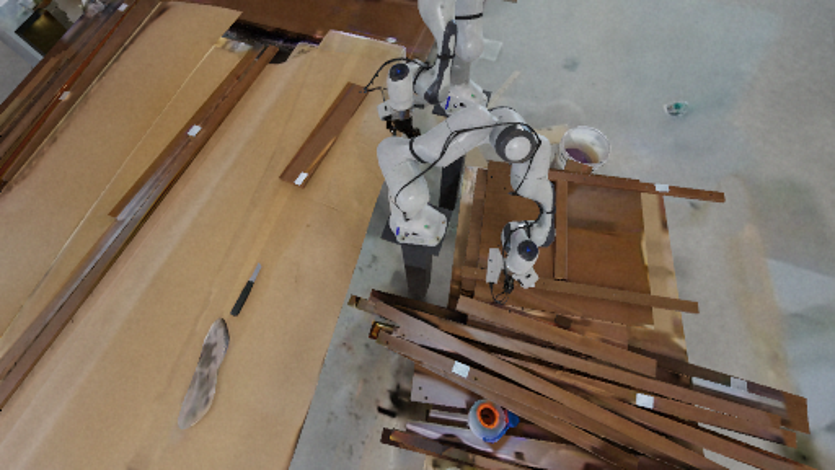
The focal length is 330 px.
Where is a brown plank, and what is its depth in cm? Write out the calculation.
Pixel: (702, 397)
Edge pixels: (399, 311), (780, 422)
Apparent span = √((780 − 399)² + (422 − 311)²) = 397 px
Actual span ≈ 145.7 cm
Depth = focal length × actual span / apparent span = 330 × 145.7 / 397 = 121.1 cm
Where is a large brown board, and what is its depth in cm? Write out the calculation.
Pixel: (605, 229)
Edge pixels: (567, 237), (645, 240)
Apparent span = √((645 − 567)² + (240 − 237)²) = 78 px
Actual span ≈ 34.5 cm
Depth = focal length × actual span / apparent span = 330 × 34.5 / 78 = 146.0 cm
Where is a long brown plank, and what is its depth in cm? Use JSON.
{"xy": [41, 346], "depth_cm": 131.4}
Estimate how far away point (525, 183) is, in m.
1.008
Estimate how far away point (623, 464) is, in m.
1.200
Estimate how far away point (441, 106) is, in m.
1.550
